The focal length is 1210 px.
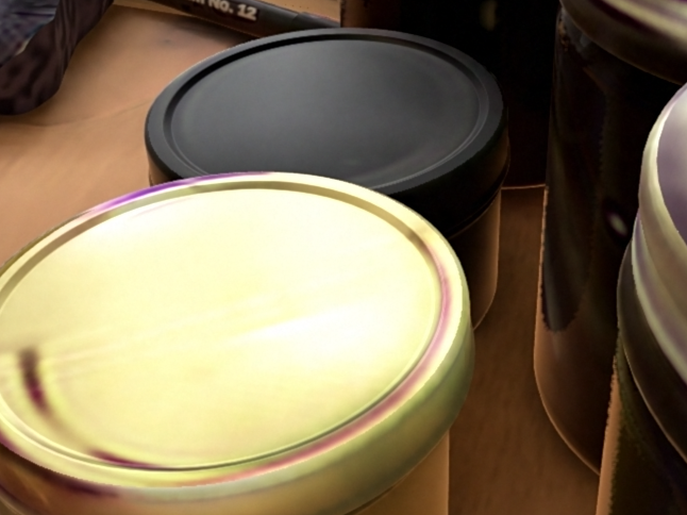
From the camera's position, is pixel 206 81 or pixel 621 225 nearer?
pixel 621 225

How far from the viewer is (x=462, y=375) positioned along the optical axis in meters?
0.156

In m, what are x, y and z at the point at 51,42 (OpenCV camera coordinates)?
(-0.073, -0.054, 0.304)

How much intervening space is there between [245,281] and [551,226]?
51 millimetres

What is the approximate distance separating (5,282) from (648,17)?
95 millimetres

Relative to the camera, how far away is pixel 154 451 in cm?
14.3

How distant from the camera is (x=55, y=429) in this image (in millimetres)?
147

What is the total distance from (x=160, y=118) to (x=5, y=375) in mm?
78

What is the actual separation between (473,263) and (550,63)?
55 millimetres

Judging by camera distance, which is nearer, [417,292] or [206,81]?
[417,292]

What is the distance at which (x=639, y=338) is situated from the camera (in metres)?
0.106

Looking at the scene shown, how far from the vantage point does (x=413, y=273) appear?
6.56 inches

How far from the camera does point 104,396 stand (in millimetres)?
151

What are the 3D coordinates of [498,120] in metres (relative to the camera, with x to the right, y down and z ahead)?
(0.027, -0.024, 0.213)

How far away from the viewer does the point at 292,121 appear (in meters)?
0.219

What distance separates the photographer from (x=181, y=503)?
137mm

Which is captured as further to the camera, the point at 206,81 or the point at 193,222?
the point at 206,81
